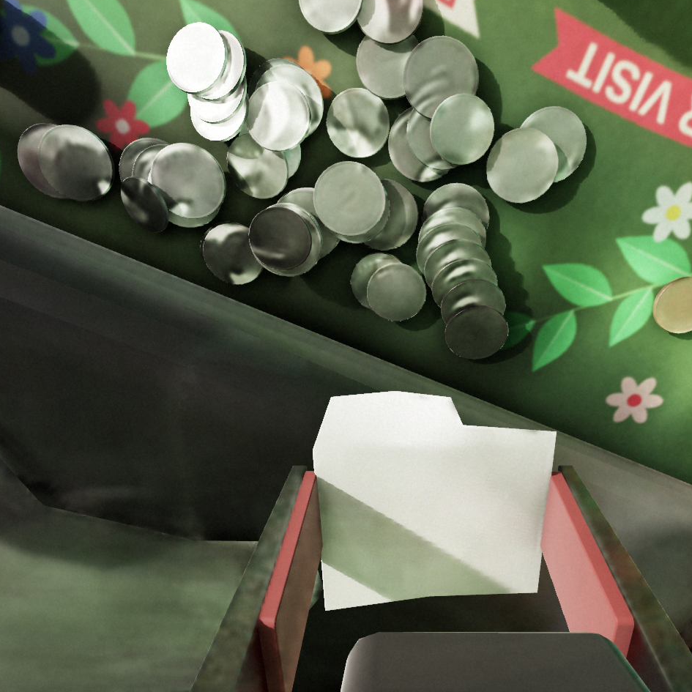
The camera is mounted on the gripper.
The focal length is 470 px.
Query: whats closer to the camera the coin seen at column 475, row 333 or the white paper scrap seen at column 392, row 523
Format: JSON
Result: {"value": "white paper scrap"}
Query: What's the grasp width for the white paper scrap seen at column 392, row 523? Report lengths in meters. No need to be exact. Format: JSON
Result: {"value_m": 0.06}
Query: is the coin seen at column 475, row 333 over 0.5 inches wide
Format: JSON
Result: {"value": true}
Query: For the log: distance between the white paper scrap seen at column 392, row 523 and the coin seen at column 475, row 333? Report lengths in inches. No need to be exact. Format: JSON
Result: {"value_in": 3}
